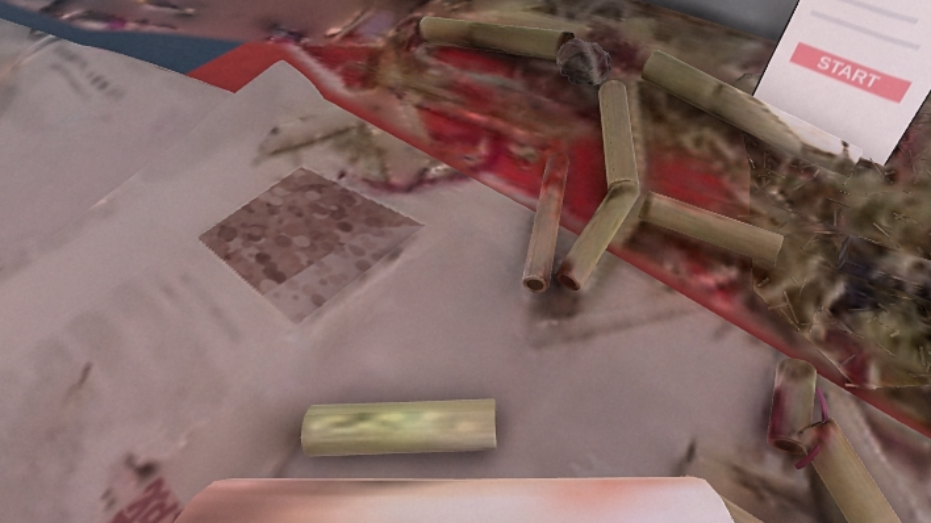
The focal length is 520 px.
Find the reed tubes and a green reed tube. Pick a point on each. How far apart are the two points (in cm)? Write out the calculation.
Reed tubes: at (798, 394), depth: about 19.0 cm
Green reed tube: at (406, 434), depth: about 18.2 cm
Gap in the image plane: about 14.2 cm
Depth gap = 19.0 - 18.2 = 0.8 cm
Total distance = sqrt(gap in the image plane^2 + depth gap^2) = sqrt(14.2^2 + 0.8^2) = 14.2 cm
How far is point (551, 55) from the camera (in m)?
0.304
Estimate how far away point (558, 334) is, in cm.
22.0
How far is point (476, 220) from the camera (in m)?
0.256
